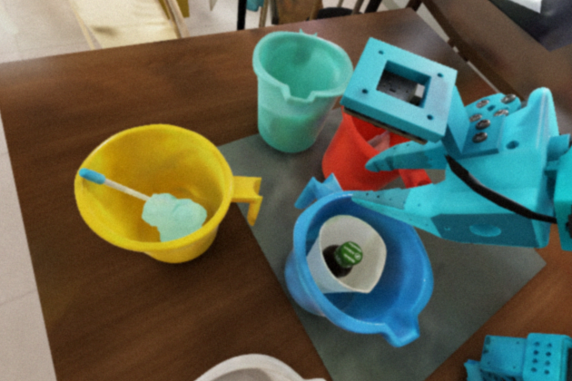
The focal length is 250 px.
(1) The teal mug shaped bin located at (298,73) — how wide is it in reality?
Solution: Around 10.8 centimetres, I'd say.
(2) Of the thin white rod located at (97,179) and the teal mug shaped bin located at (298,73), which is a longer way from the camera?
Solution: The teal mug shaped bin is more distant.
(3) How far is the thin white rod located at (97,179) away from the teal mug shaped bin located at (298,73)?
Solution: They're about 31.0 centimetres apart.
